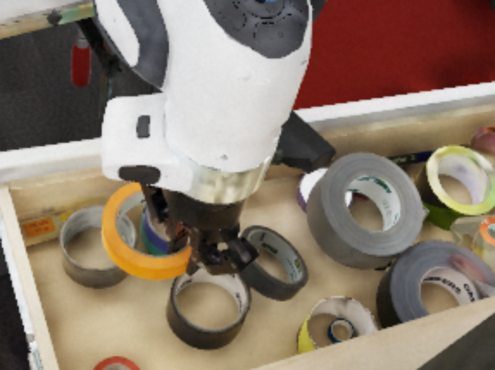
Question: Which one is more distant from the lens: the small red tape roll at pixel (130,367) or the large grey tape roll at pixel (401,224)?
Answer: the large grey tape roll

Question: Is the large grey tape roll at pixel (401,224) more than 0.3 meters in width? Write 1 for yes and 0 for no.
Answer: 0

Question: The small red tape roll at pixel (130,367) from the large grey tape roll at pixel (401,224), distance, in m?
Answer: 0.365 meters

